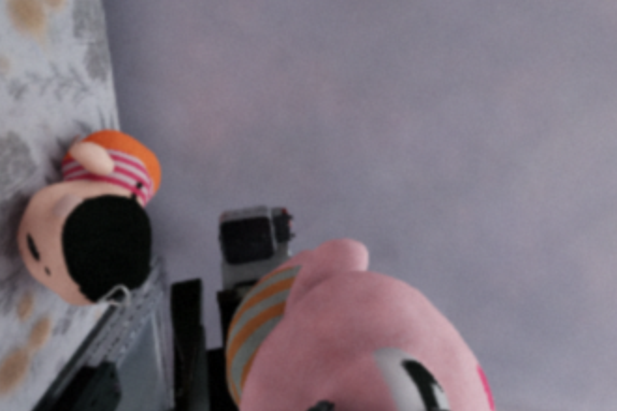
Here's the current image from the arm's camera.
Tell me how much farther the gripper must advance to line up with the stuffed toy located at [73, 232].
Answer:
216 millimetres.
I need to line up with the stuffed toy located at [73, 232]. How far sideways?
Answer:
234 millimetres left.
